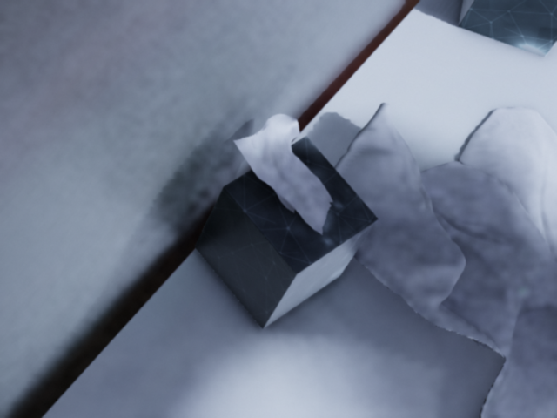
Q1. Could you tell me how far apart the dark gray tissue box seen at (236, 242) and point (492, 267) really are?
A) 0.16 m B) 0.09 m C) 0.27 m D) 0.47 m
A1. C

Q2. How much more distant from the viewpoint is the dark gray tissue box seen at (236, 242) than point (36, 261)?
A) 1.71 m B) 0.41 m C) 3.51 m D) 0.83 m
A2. B

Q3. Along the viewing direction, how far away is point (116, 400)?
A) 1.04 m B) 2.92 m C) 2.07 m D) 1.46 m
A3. D

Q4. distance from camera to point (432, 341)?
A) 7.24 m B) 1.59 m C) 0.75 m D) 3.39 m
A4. B

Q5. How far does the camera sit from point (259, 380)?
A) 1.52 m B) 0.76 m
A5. A

